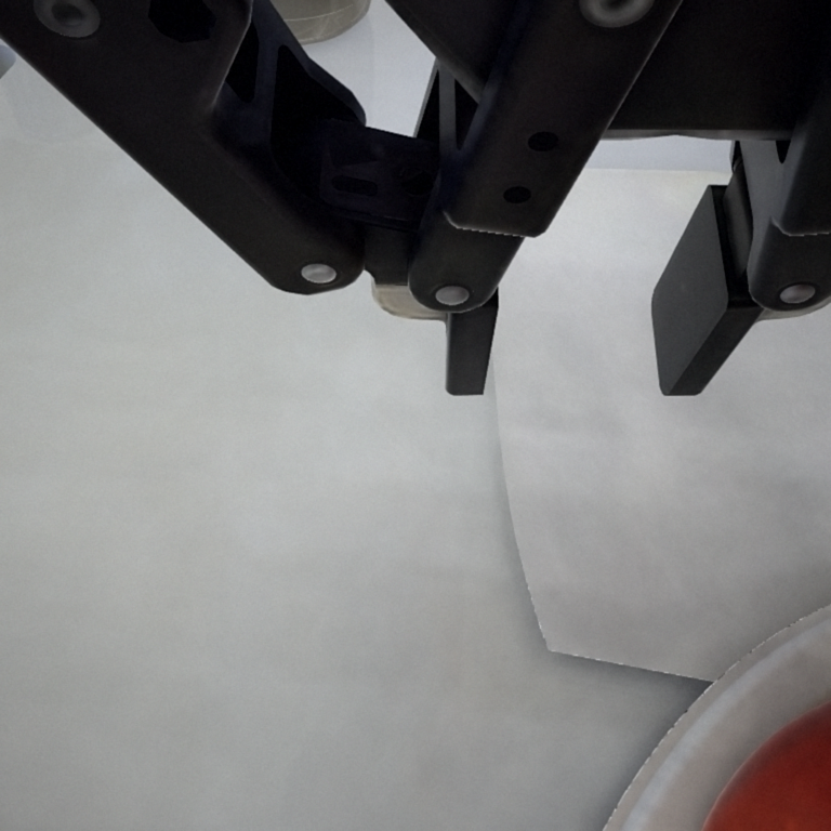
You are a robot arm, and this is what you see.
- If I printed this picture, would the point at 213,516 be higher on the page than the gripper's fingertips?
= no
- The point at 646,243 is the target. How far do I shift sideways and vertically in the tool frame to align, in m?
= right: 0.035 and up: 0.063
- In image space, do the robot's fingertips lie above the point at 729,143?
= no
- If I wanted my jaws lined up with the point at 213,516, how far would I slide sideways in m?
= left: 0.073
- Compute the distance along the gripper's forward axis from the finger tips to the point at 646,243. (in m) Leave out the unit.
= 0.061
